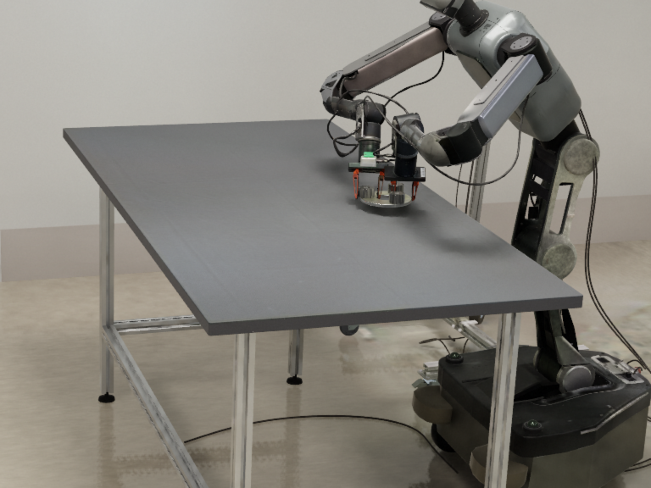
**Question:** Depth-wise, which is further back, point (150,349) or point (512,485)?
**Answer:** point (150,349)

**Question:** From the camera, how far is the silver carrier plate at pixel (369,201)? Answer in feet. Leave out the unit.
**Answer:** 13.1

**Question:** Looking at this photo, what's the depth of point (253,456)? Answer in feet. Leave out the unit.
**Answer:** 15.1

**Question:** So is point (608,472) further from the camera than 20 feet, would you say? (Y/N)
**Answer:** N

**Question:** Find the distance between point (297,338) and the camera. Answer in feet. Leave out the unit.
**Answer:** 16.8

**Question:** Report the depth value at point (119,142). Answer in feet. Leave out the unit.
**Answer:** 15.1

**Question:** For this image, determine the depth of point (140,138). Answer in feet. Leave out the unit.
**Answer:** 15.4

